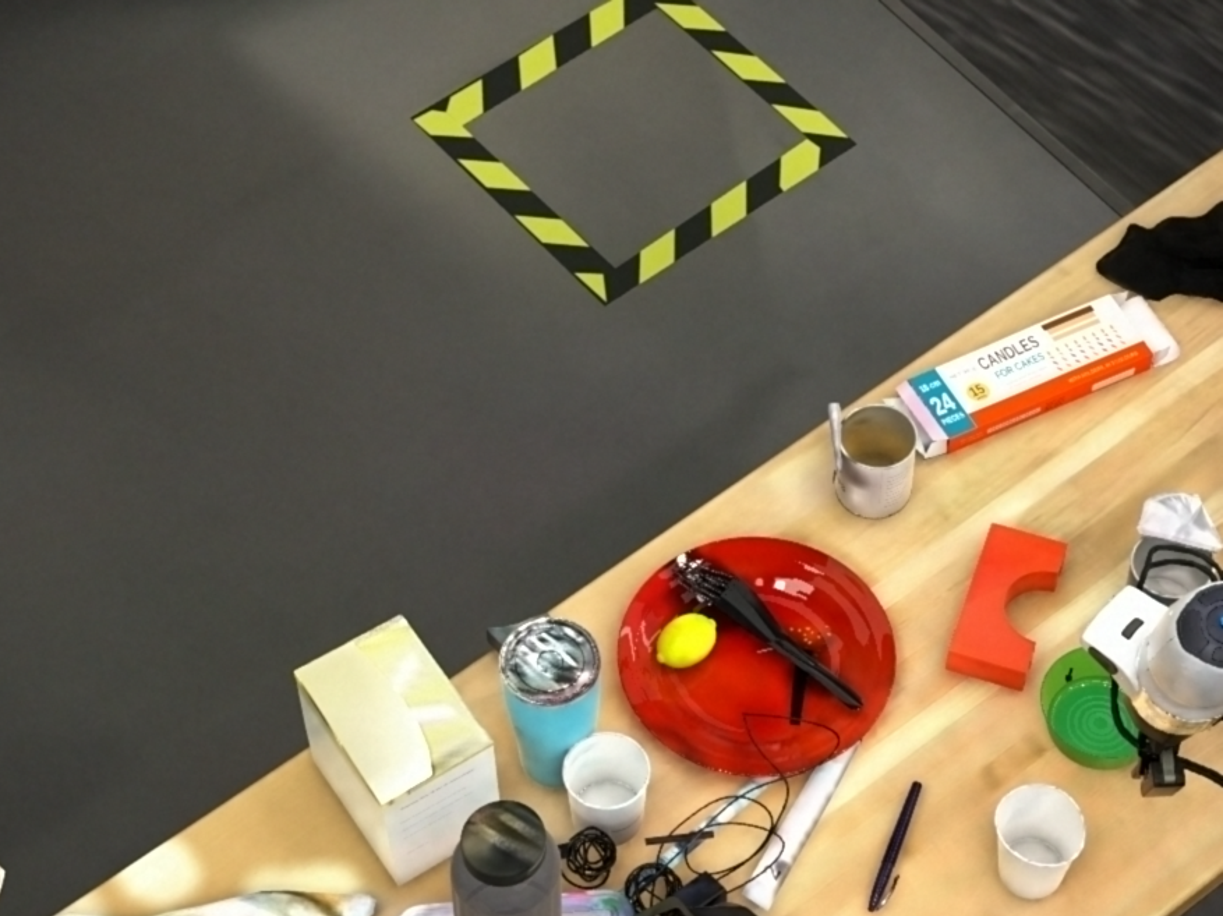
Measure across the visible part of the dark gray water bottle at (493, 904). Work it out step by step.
Physical size ≈ 9.0 cm
Opposite edges: (453, 904), (561, 904)
Size in the image = 561 - 453 = 108 px
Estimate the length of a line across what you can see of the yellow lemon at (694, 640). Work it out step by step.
Physical size ≈ 5.3 cm
Opposite edges: (658, 640), (715, 640)
Size in the image = 715 - 658 = 57 px
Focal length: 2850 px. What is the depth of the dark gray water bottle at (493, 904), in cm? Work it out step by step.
Distance = focal length * physical size / size in the image = 2850 * 9.0 / 108 = 237.5 cm
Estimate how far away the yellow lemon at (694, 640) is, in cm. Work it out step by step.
Distance = focal length * physical size / size in the image = 2850 * 5.3 / 57 = 265.0 cm
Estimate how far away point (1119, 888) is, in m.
2.548
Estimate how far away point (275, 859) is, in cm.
260.5
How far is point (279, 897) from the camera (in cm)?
254.7
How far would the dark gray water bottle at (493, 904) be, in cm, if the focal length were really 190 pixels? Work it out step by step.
Distance = focal length * physical size / size in the image = 190 * 9.0 / 108 = 15.8 cm
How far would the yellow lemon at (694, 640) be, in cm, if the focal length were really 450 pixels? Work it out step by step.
Distance = focal length * physical size / size in the image = 450 * 5.3 / 57 = 41.8 cm
